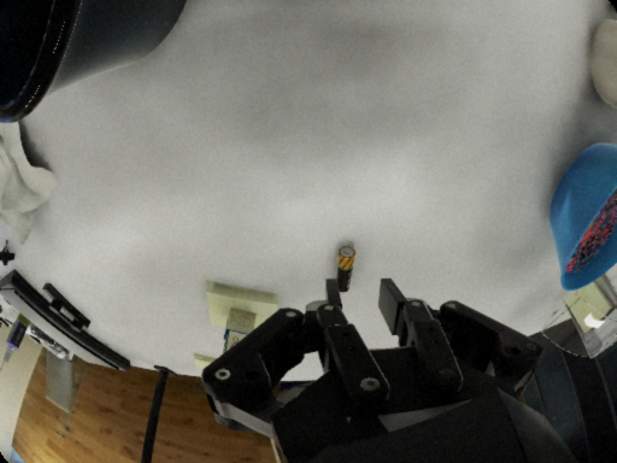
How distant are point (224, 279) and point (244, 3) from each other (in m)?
0.238

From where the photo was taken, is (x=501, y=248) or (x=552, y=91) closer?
(x=552, y=91)

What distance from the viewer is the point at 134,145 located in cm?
15.6

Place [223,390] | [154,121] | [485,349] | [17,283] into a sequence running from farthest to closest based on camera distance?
[17,283] → [154,121] → [485,349] → [223,390]

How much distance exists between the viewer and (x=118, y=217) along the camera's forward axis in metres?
0.202

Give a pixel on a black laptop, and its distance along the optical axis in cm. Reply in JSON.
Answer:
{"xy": [30, 303], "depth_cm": 31.5}

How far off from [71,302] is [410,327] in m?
0.548

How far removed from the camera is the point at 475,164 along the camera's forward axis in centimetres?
16.5

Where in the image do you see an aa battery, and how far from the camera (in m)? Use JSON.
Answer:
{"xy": [345, 276], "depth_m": 0.227}

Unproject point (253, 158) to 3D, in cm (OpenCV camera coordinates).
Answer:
(-3.7, -4.9, 16.8)

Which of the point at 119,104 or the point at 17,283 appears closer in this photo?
the point at 119,104

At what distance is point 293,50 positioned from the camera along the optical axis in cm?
12.1

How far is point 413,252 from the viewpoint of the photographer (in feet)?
0.747

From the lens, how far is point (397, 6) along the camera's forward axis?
0.100m

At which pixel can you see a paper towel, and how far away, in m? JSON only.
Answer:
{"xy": [19, 181], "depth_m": 0.156}

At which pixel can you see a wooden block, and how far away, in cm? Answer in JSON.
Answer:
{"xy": [247, 322], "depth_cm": 26.7}

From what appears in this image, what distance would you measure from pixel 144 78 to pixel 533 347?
0.822ft

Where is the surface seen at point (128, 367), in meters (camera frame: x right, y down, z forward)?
(-0.473, 0.356, 0.507)

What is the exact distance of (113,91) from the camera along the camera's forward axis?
12.6 cm

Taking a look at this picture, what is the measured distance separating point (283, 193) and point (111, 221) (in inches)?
6.93

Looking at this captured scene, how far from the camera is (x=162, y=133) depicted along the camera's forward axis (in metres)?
0.152
